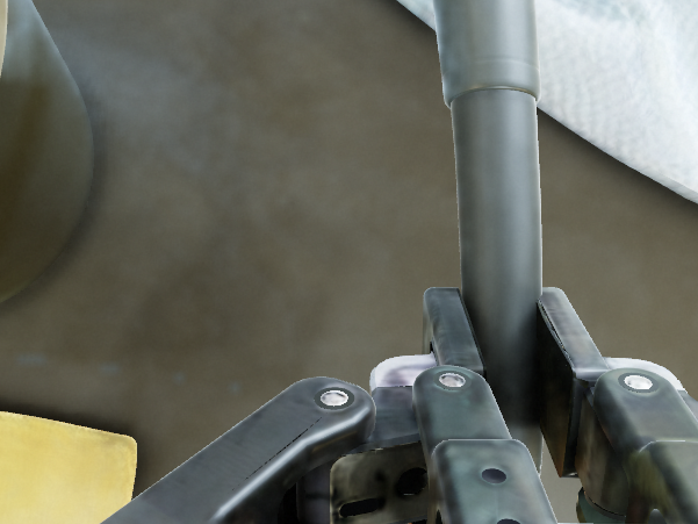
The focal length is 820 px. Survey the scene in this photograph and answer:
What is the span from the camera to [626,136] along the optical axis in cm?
33.1

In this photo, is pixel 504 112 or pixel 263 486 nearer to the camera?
pixel 263 486

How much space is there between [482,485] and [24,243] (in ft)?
0.629

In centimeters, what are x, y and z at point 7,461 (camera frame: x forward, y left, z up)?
(29.7, 12.6, -7.4)

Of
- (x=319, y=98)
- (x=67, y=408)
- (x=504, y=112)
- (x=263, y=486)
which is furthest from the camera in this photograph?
(x=319, y=98)

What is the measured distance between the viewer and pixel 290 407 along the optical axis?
0.119 meters

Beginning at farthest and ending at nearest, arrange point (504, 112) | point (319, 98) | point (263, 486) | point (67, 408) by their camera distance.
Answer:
point (319, 98)
point (67, 408)
point (504, 112)
point (263, 486)

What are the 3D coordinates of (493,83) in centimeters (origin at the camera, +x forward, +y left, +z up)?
(17.0, -2.9, 3.7)

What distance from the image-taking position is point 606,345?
0.340m

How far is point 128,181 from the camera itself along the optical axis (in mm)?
316

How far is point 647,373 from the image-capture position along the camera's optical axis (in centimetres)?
12.9

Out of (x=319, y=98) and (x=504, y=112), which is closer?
(x=504, y=112)

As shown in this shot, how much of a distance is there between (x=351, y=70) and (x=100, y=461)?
7.12 inches

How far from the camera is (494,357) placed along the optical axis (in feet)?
0.516

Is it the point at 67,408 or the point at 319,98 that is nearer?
the point at 67,408

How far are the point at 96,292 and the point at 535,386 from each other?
20.5 cm

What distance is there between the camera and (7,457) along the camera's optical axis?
0.297 meters

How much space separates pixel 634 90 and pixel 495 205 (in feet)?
0.635

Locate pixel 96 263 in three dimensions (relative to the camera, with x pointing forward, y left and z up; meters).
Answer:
(0.313, 0.098, 0.000)

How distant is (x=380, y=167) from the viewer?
0.331 meters

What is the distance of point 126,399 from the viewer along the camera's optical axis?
0.312 meters

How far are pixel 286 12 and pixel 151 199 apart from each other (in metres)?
0.092

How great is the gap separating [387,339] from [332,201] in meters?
0.059
